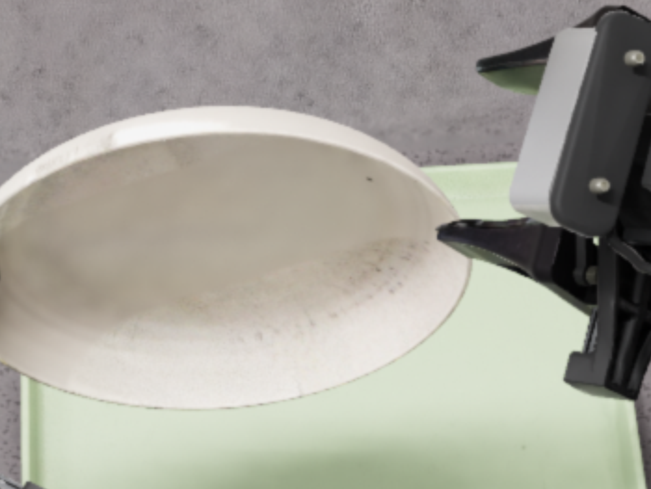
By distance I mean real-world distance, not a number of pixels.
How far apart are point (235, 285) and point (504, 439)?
0.782ft

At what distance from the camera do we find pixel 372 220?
5.598 ft

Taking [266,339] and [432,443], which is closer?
[266,339]

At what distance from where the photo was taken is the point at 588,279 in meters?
1.524

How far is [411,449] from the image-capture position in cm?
193.5

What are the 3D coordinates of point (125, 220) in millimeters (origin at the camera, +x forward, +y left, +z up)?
(1696, 76, 9)

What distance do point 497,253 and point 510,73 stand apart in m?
0.070

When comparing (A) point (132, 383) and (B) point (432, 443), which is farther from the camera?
(B) point (432, 443)

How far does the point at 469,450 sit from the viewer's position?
1.934m

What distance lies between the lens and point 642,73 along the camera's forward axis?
4.782 ft

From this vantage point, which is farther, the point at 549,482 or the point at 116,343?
the point at 549,482

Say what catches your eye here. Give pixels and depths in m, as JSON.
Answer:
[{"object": "cream plate", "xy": [99, 255], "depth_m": 1.715}]

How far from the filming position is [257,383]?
1.767m

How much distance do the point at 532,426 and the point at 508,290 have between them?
0.256 ft

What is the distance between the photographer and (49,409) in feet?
6.400

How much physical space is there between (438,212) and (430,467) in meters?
0.266

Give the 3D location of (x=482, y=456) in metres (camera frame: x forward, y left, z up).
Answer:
(1.932, -0.068, -0.091)

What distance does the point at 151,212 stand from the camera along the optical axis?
169.2 cm
